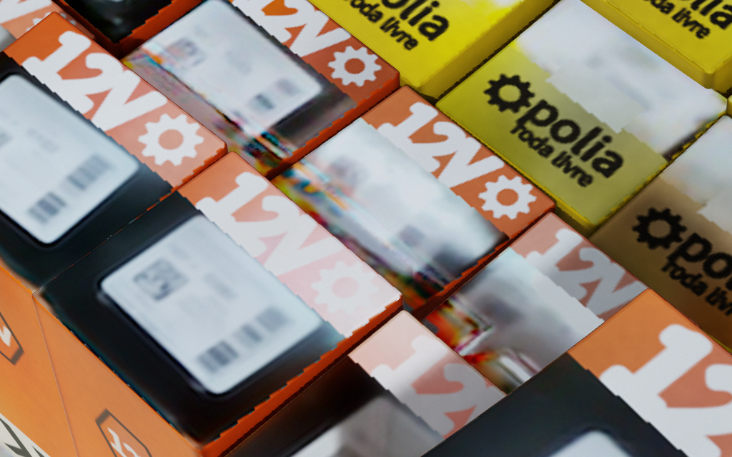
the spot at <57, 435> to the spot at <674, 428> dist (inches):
8.9
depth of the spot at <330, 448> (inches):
23.5
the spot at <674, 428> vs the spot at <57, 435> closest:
spot at <674, 428>
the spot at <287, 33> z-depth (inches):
27.8
